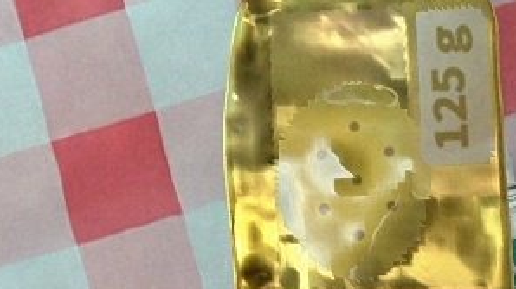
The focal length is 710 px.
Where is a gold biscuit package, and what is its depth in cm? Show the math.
Pixel: (390, 6)
Endpoints: (226, 197), (507, 179)
Apparent size = √((507 − 226)² + (197 − 179)²) = 282 px
True size ≈ 5.1 cm
Depth = focal length × true size / apparent size = 710 × 5.1 / 282 = 12.8 cm
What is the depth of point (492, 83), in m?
0.131
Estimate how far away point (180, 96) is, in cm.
26.8
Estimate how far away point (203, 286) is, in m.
0.264
